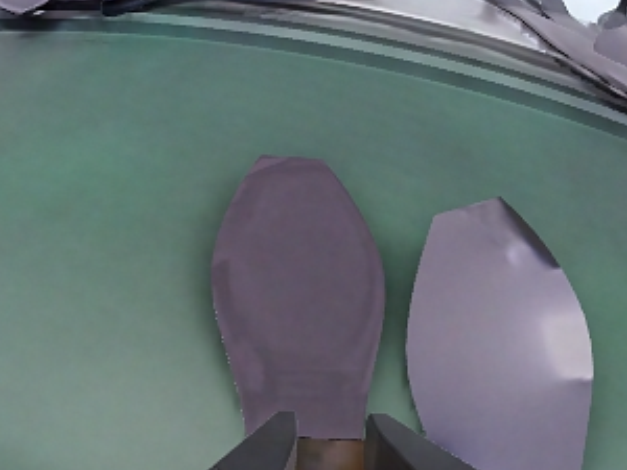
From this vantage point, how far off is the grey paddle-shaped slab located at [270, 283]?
approx. 8.9 inches
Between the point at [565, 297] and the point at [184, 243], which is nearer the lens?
the point at [565, 297]
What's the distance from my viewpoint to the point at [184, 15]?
approx. 16.7 inches
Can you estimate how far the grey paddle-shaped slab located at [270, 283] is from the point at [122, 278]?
approx. 2.9 inches
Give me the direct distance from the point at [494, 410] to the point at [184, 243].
approx. 6.5 inches
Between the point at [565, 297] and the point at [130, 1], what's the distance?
approx. 16.5 inches
